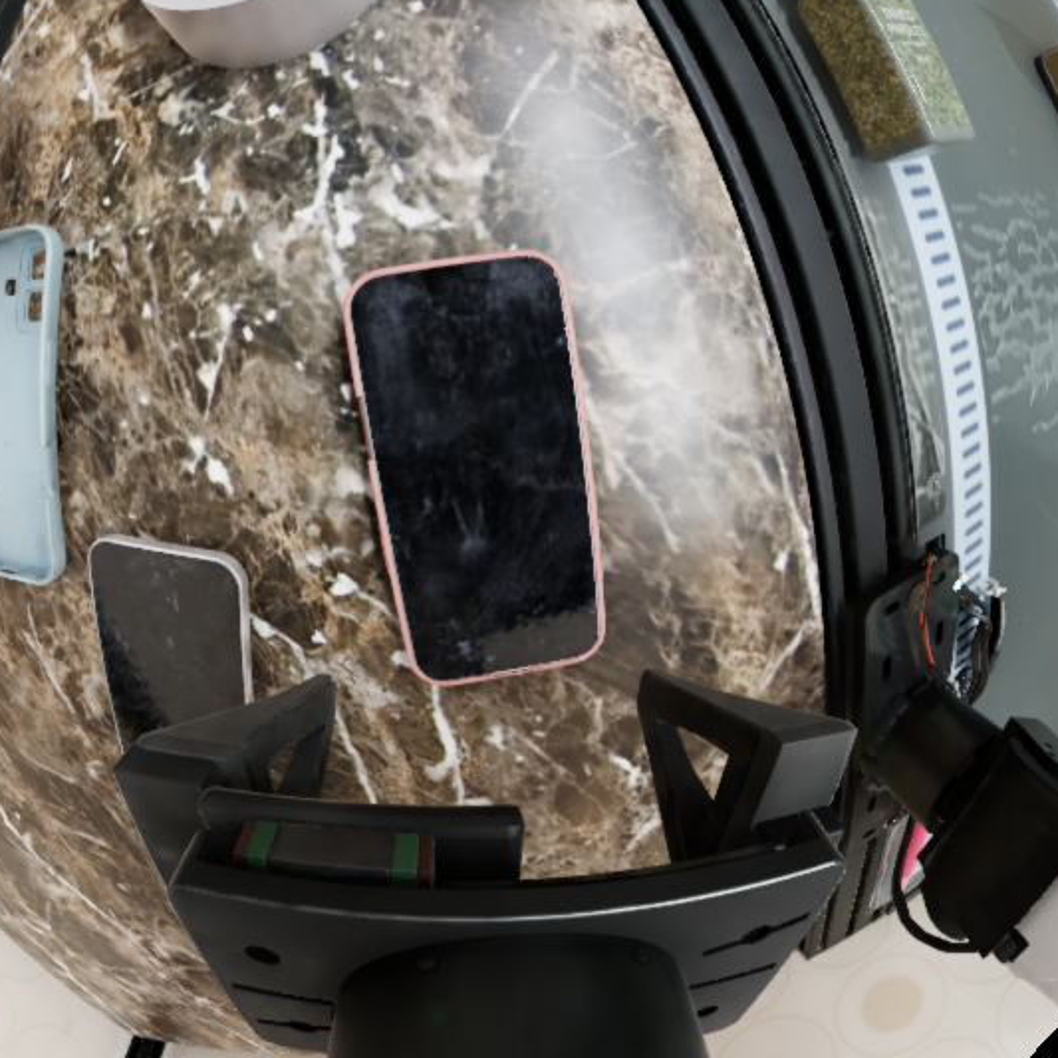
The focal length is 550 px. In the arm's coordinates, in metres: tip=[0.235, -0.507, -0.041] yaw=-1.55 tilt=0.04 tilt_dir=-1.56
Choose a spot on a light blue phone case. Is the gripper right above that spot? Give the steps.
Light blue phone case: at (0, 425)
Going straight down, the gripper lands at: (481, 641)
Gap right in the picture ≈ -0.205 m
Gap up in the picture ≈ 0.085 m
Picture right, in the arm's axes = (cos(yaw), sin(yaw)) = (cos(-1.55), sin(-1.55)) = (0.021, -1.000)
Picture up, in the arm's axes = (-sin(yaw), cos(yaw)) = (1.000, 0.021)
Move = gap right * picture right + gap up * picture up = -0.205 * (0.021, -1.000) + 0.085 * (1.000, 0.021) = (0.081, 0.207) m
Goal = tip + move = (0.235, -0.507) + (0.081, 0.207) = (0.316, -0.300) m
Distance to move = sqrt(0.081^2 + 0.207^2) = 0.222 m
Lined up (within 0.02 m)? 0.222 >= 0.02, so no
